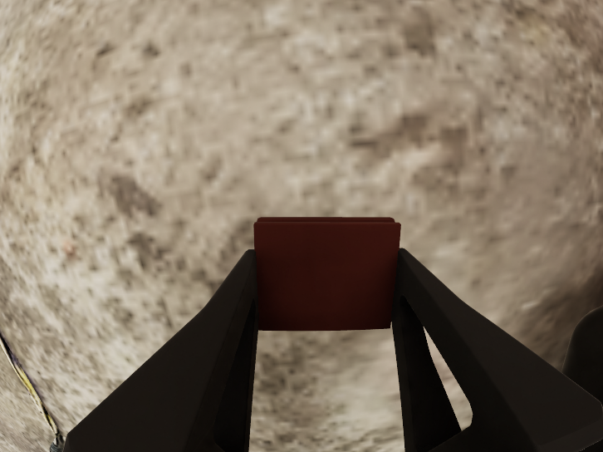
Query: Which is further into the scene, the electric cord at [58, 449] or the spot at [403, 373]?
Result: the electric cord at [58, 449]
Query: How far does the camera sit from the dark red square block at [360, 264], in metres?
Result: approximately 0.099 m
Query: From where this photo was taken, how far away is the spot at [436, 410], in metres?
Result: approximately 0.080 m
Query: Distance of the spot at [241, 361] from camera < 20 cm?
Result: yes
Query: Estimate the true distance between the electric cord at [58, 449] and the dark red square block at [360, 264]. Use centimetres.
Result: approximately 36.1 cm
